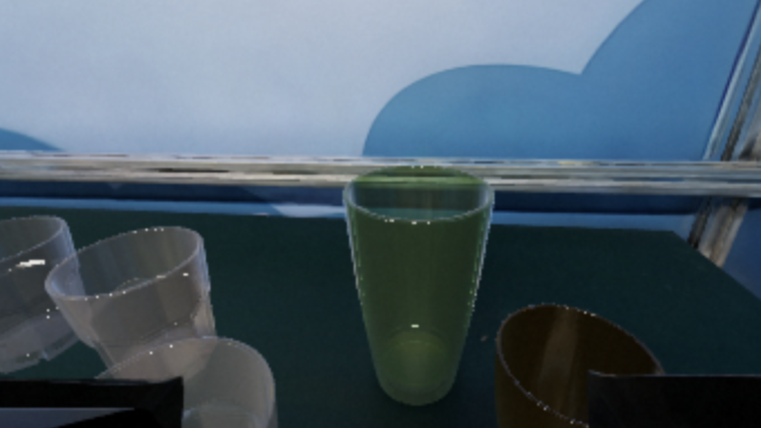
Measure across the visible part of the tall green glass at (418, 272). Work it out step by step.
Real size ≈ 15.3 cm
Endpoints: (418, 165), (418, 405)
Size in the image = 405 − 165 = 240 px
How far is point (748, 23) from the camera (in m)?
0.357
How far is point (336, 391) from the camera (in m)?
0.242
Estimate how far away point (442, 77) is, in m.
0.406
